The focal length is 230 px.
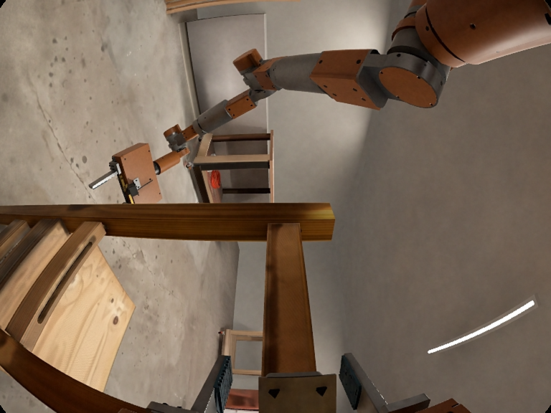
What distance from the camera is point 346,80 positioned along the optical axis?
0.233 m

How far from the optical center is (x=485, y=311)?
3.437 feet

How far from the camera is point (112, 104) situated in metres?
0.988

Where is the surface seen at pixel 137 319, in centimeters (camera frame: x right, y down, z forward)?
(-90.3, 73.9, 122.2)

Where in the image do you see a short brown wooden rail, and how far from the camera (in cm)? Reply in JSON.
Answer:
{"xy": [288, 266], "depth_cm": 26.3}

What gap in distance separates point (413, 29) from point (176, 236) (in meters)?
0.425

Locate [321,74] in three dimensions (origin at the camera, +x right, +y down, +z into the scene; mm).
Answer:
(59, -168, 262)

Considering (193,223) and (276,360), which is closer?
(276,360)

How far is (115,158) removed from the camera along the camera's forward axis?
0.438 m

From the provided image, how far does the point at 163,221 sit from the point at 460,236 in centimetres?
199.2

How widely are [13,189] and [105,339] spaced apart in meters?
0.618

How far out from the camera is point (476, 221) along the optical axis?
126.8cm

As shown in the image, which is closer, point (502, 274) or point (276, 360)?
point (276, 360)

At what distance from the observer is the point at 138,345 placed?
3.822 ft

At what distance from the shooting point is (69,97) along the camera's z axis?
0.661m

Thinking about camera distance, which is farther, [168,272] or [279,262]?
[168,272]

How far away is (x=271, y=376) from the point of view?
0.073 m

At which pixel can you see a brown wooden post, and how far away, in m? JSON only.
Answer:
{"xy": [242, 224], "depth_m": 0.335}

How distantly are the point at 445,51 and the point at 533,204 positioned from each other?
4.741ft
